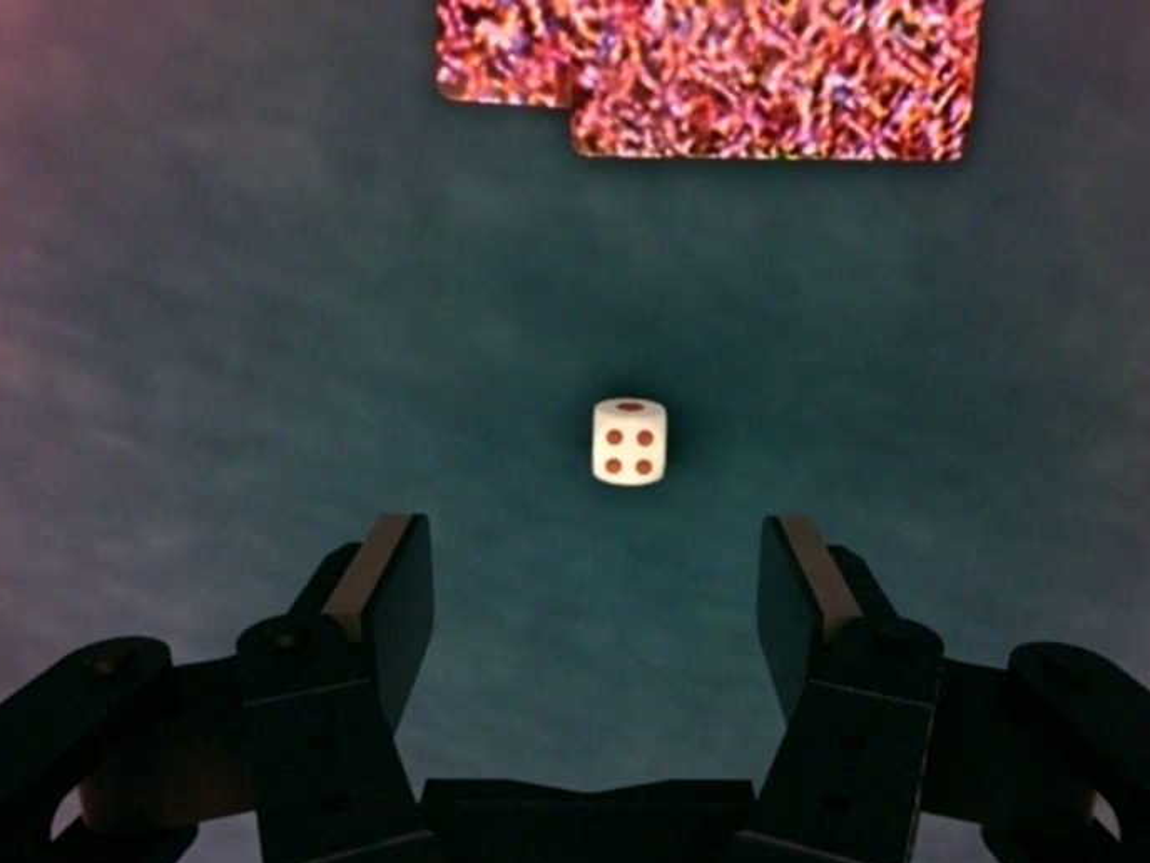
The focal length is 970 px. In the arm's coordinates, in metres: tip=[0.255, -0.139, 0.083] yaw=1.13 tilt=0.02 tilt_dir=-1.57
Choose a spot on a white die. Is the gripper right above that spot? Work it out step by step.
White die: at (617, 457)
Spot straight below the gripper: (603, 438)
Offset right in the image: about 0.003 m
Offset up in the image: about -0.005 m
Image right, in the arm's axes = (cos(yaw), sin(yaw)) = (cos(1.13), sin(1.13)) = (0.427, 0.904)
Image up, in the arm's axes = (-sin(yaw), cos(yaw)) = (-0.904, 0.427)
Move = offset right * image right + offset up * image up = 0.003 * (0.427, 0.904) + (-0.005) * (-0.904, 0.427) = (0.006, 0.001) m
Goal = tip + move = (0.255, -0.139) + (0.006, 0.001) = (0.261, -0.138) m
Distance to move = sqrt(0.006^2 + 0.001^2) = 0.006 m
Lined up (within 0.02 m)? 0.006 < 0.02, so yes
